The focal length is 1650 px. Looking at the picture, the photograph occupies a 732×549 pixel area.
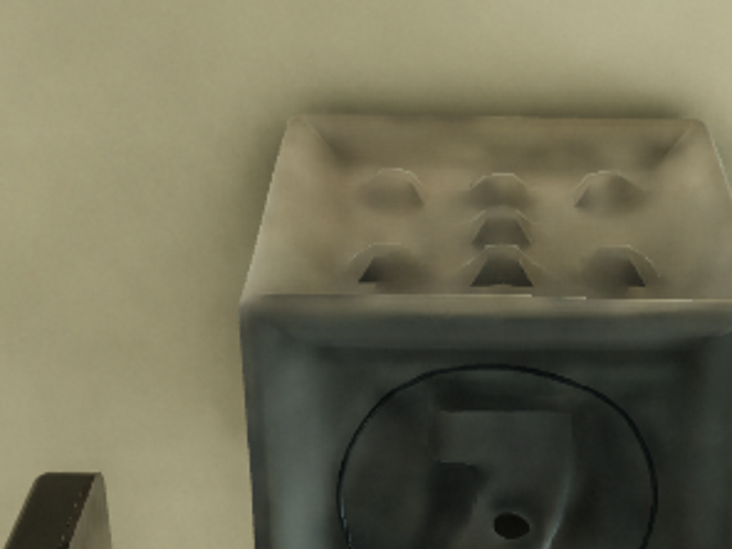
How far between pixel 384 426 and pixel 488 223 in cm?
2.8

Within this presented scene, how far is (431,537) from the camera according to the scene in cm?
18.8

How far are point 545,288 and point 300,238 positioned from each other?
0.095 feet

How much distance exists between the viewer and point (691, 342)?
17.3 cm

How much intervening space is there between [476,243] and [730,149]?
1.82 inches

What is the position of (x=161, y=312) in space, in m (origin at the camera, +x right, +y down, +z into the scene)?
(-0.029, 0.005, 0.236)

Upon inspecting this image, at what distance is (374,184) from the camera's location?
0.673 ft

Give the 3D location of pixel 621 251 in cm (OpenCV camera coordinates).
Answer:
(2.9, -0.3, 18.5)

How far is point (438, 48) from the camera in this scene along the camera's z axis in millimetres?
216

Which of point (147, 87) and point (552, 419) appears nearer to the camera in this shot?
point (552, 419)

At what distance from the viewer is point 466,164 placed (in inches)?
8.45

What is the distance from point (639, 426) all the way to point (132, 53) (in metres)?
0.085

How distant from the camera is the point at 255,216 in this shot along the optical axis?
0.750 ft

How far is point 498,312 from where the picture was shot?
0.171 meters

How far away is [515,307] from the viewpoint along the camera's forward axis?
0.561 feet
